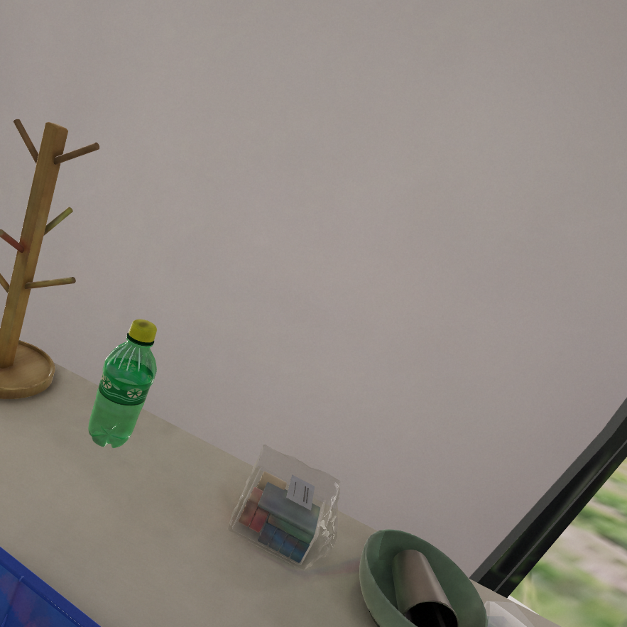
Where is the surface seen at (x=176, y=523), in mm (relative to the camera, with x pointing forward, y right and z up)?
(528, -152, -231)

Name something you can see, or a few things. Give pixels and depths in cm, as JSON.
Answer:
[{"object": "wooden mug tree", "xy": [15, 364], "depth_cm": 63.0}, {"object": "clear package", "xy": [289, 514], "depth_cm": 54.4}, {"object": "green soda bottle", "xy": [117, 402], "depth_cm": 55.2}]

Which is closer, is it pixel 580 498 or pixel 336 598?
pixel 336 598

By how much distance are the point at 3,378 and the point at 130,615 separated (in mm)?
349

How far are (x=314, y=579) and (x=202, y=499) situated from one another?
155 millimetres

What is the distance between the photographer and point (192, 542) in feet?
1.69

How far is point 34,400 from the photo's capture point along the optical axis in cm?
60.2

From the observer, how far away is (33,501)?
46.8 cm

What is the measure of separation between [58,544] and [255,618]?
200 millimetres

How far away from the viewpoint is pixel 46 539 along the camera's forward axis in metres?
0.44

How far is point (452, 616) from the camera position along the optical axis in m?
0.52

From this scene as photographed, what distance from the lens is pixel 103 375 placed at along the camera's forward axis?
1.824ft

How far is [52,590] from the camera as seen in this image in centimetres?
33.5

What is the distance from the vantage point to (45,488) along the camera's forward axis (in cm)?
48.8

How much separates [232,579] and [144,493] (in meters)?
0.14

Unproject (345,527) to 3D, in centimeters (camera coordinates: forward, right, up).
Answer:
(65.1, 3.8, -28.0)

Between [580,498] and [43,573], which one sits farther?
[580,498]

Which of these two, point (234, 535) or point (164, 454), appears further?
point (164, 454)
